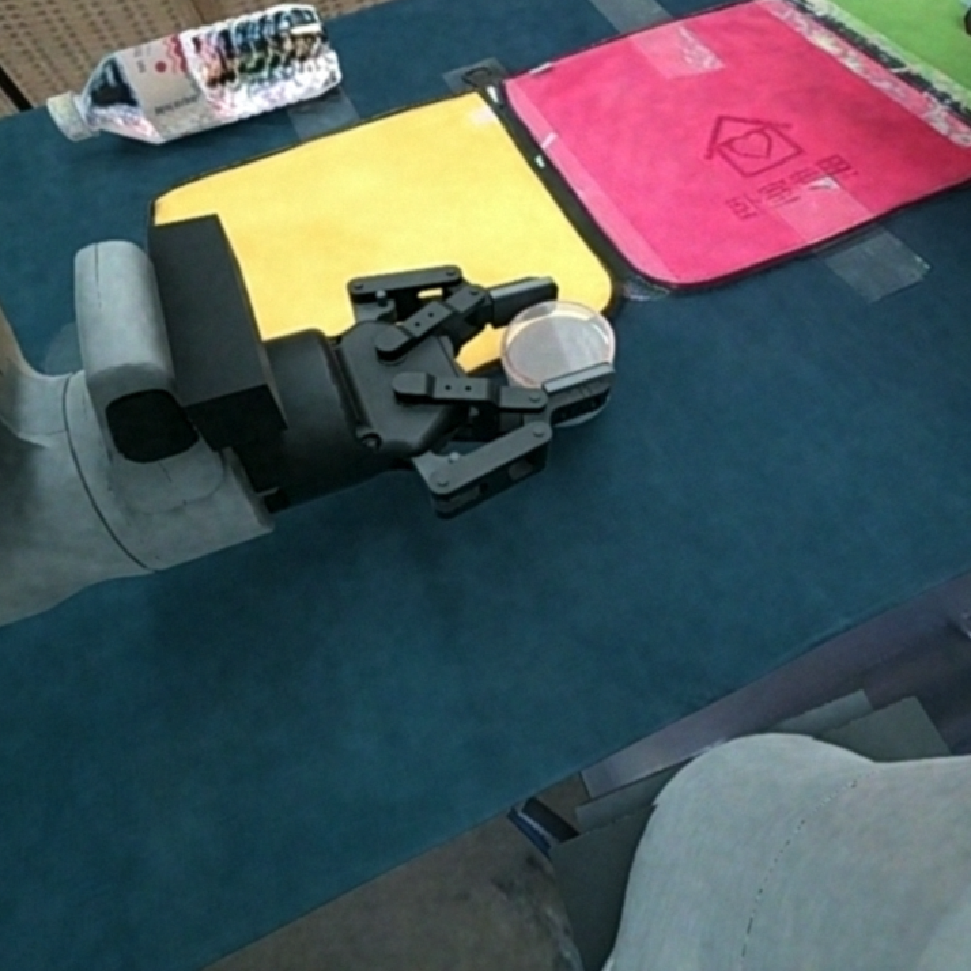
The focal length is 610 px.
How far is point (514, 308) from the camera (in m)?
0.32
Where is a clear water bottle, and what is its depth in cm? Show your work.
Position in the image: (192, 84)
Edges: (75, 115), (328, 40)
Apparent span = sqrt((328 - 75)^2 + (115 - 40)^2) = 264 px
Actual span ≈ 21.3 cm
Distance from the camera = focal length * actual span / apparent span = 610 * 21.3 / 264 = 49.2 cm
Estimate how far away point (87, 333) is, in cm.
18.4
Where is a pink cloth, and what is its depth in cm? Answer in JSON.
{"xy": [631, 154], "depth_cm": 46.8}
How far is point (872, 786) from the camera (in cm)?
12.1
